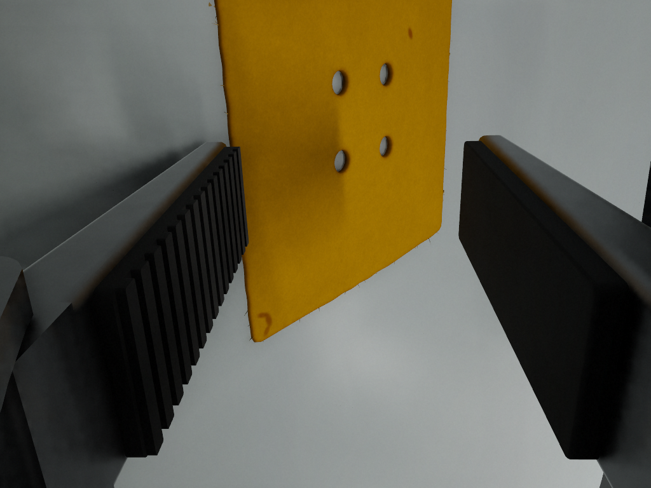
- point 35,157 distance to camera: 9.1 centimeters.
- depth reading for point 329,337: 16.8 centimeters.
- d(point 156,2, point 329,337): 10.2 centimeters.
- point 75,152 distance from lens: 9.6 centimeters.
